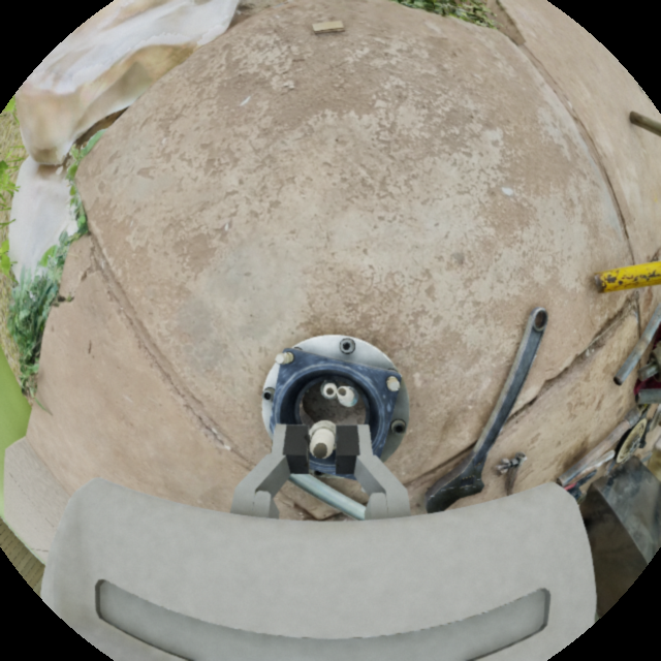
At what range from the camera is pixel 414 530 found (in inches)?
2.55

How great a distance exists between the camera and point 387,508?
0.256 ft

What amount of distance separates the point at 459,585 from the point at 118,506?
11.3 centimetres

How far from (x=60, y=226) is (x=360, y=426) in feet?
2.370

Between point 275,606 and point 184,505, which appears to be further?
point 184,505

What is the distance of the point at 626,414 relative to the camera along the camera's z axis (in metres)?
0.286

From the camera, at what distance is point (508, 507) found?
2.57 inches

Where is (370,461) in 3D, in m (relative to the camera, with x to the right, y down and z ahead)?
(0.015, 0.050, 0.096)

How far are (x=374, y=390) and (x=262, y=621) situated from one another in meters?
0.169

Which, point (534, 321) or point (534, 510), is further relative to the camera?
point (534, 321)

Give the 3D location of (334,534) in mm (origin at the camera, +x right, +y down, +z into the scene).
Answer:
(1, 61, 65)

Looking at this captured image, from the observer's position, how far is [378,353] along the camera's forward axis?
0.224m

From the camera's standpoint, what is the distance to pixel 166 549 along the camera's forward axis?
5.4 centimetres

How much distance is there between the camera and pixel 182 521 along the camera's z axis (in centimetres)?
6.3

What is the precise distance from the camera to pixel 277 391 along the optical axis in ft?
0.691

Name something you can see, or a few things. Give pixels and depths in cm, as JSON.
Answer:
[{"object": "adjustable wrench", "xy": [467, 483], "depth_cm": 28.7}, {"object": "yellow metal stand", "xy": [605, 280], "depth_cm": 20.6}, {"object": "grey pipe", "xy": [620, 374], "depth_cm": 25.4}]

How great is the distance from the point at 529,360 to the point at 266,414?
0.287 metres
